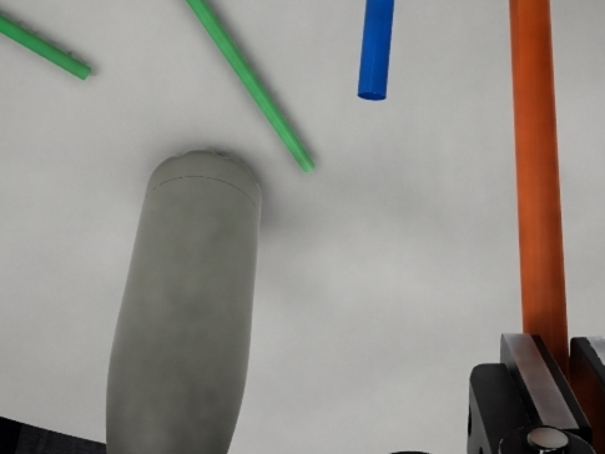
Q1. Tell me the distance from the viewpoint to the grey bottle at <177, 302>.
1. 0.451 m 2. 0.775 m
A1. 1

Q2. Please determine how far apart the orange stick at <532, 245> and point <180, 270> are.
1. 0.320 m 2. 0.551 m
A2. 1

Q3. What's farther from the viewpoint: the green stick at <245, 76> or point <67, 326>?
1. point <67, 326> 2. the green stick at <245, 76>
A3. 1

Q4. Of the blue straw at <378, 62> and the orange stick at <532, 245>, which has the smaller depth?
1. the blue straw 2. the orange stick
A4. 2

Q5. Which one's further back, point <180, 270> or point <6, 311>?
1. point <6, 311> 2. point <180, 270>
A5. 1

Q6. How far are the green stick at <245, 76> and point <332, 261> from each other?
1. 0.334 m 2. 0.166 m 3. 0.082 m 4. 0.673 m
A6. 2

Q7. How far is point <87, 394> from me, looking through this camera?
1. 0.454 m 2. 1.173 m 3. 0.283 m 4. 0.730 m
A7. 4

